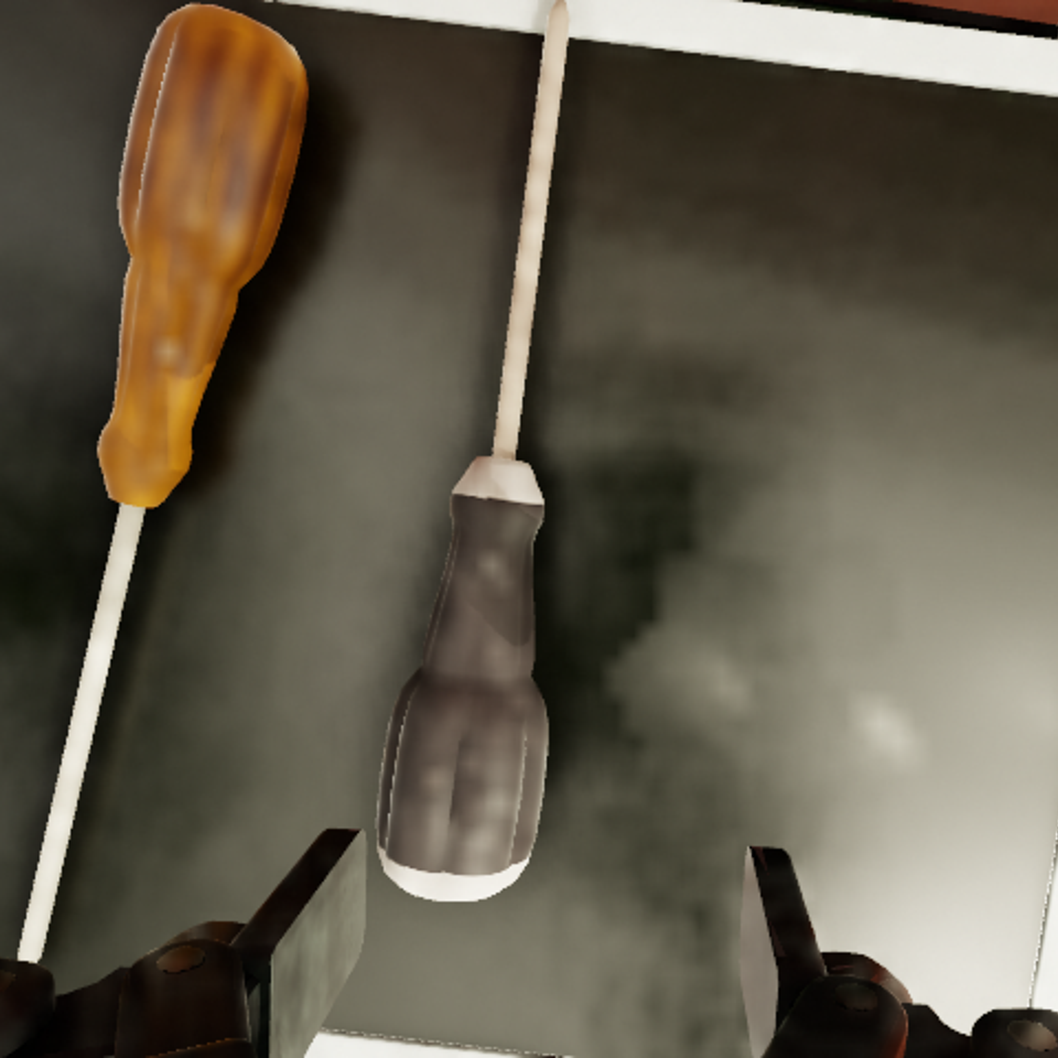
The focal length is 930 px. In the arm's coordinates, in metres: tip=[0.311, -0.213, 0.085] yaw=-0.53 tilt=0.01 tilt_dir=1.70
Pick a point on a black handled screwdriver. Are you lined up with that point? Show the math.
Black handled screwdriver: pixel (457, 715)
Spot straight below the gripper: (584, 758)
Error right in the picture ~ -0.024 m
Error up in the picture ~ 0.019 m
Picture right, in the arm's axes = (cos(yaw), sin(yaw)) = (cos(-0.53), sin(-0.53)) = (0.863, -0.506)
Picture up, in the arm's axes = (-sin(yaw), cos(yaw)) = (0.506, 0.863)
Move = error right * picture right + error up * picture up = -0.024 * (0.863, -0.506) + 0.019 * (0.506, 0.863) = (-0.011, 0.029) m
Goal = tip + move = (0.311, -0.213) + (-0.011, 0.029) = (0.300, -0.184) m
Length of the move = sqrt((-0.011)**2 + 0.029**2) = 0.031 m
Lined up (within 0.02 m)? 0.031 >= 0.02, so no
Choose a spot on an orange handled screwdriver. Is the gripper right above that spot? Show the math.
Orange handled screwdriver: pixel (212, 212)
Spot straight below the gripper: (584, 758)
Error right in the picture ~ -0.076 m
Error up in the picture ~ 0.113 m
Picture right, in the arm's axes = (cos(yaw), sin(yaw)) = (cos(-0.53), sin(-0.53)) = (0.863, -0.506)
Picture up, in the arm's axes = (-sin(yaw), cos(yaw)) = (0.506, 0.863)
Move = error right * picture right + error up * picture up = -0.076 * (0.863, -0.506) + 0.113 * (0.506, 0.863) = (-0.008, 0.136) m
Goal = tip + move = (0.311, -0.213) + (-0.008, 0.136) = (0.303, -0.077) m
Length of the move = sqrt((-0.008)**2 + 0.136**2) = 0.136 m
Lined up (within 0.02 m)? 0.136 >= 0.02, so no
